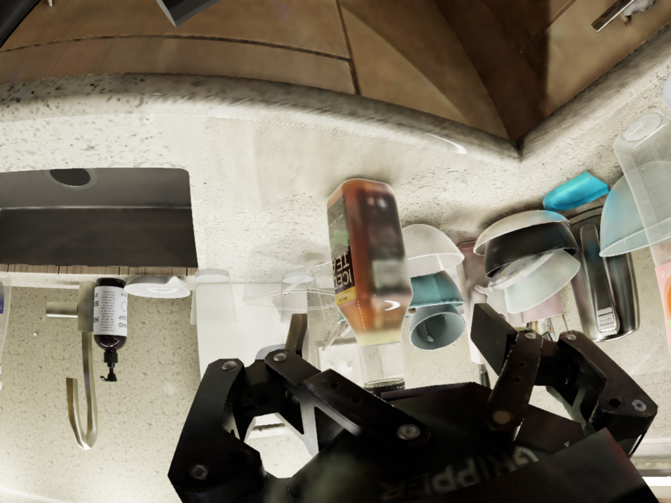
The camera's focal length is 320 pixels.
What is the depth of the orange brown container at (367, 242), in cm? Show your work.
True span ≈ 19.6 cm
Edges: (360, 178), (384, 386)
Apparent span = √((384 - 360)² + (386 - 178)²) = 209 px
Distance = focal length × true span / apparent span = 320 × 19.6 / 209 = 30.0 cm
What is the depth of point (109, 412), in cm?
55.2
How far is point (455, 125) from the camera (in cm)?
28.0
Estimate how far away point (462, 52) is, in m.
0.410
